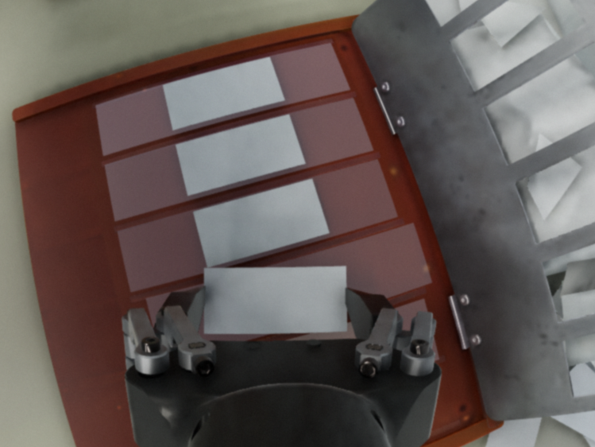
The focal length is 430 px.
What's the camera depth reading for the white strip near [268, 288]? I need it in cm.
22.7 centimeters
i need the depth for the slotted board near [492, 371]
I need it in cm.
23.9 centimeters
Does pixel [96, 394] fall at a range of less than 20 centimeters from the camera?
no
At what distance from the camera does pixel [476, 418] appear? I need it in cm.
25.0 centimeters
How far from the camera would you say pixel [299, 353] is? I need it in cm.
13.2 centimeters
What's the depth to pixel [25, 6]? I need it in cm.
29.7 centimeters
Give the depth of pixel [509, 79] relative to the camera. I need it in cm.
21.0 centimeters
